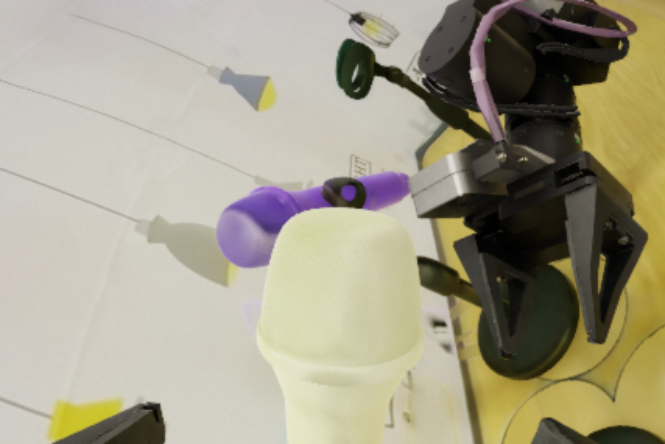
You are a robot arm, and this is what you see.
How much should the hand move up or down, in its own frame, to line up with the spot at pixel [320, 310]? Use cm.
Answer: up: 1.7cm
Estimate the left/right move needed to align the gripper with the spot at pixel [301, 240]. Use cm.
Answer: left: 1.2cm
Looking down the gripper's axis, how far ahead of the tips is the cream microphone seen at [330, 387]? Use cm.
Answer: approximately 2.6cm
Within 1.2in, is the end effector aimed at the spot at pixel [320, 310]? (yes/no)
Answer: yes
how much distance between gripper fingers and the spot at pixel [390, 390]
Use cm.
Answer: approximately 3.9cm
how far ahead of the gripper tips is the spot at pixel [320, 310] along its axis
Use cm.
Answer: approximately 2.9cm
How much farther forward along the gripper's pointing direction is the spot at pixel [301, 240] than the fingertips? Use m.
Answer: approximately 0.038m
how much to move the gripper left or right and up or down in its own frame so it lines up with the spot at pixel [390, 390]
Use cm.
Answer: right: 1.2cm and down: 1.3cm
